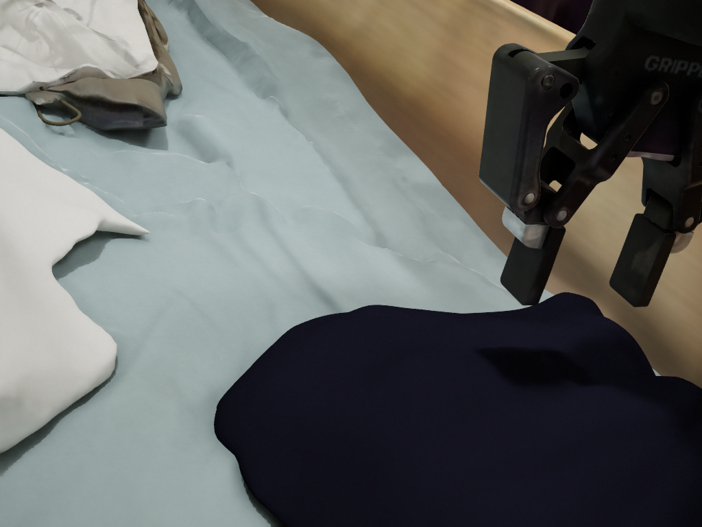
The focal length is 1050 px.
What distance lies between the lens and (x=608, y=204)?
27.59 inches

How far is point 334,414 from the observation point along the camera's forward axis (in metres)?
0.44

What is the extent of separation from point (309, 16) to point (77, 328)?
2.083ft

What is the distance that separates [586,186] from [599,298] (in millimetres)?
307

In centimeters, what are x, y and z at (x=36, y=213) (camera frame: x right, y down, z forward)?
(-18.1, -2.9, 60.7)

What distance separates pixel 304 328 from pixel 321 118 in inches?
16.90

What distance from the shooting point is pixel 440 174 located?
870 millimetres

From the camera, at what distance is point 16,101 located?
79.8 cm

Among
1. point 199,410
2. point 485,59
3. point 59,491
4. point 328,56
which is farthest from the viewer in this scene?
point 328,56

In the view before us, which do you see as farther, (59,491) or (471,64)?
(471,64)

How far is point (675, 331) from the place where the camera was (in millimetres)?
649

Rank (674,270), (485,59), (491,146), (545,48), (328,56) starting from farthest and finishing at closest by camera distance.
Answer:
1. (328,56)
2. (485,59)
3. (545,48)
4. (674,270)
5. (491,146)

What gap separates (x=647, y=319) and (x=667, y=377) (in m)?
0.21

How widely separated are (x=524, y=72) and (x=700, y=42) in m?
0.06

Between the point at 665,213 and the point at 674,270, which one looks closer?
the point at 665,213

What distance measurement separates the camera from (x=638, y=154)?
42.1cm

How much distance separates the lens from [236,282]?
2.064ft

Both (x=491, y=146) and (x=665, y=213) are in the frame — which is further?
(x=665, y=213)

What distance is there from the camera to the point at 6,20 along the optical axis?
2.864 ft

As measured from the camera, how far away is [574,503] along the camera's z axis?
0.40 m

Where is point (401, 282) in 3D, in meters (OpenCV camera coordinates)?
(0.034, 0.013, 0.703)

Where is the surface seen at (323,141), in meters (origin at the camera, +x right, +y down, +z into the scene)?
(-0.023, -0.104, 0.899)

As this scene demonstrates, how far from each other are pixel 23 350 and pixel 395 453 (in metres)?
0.17
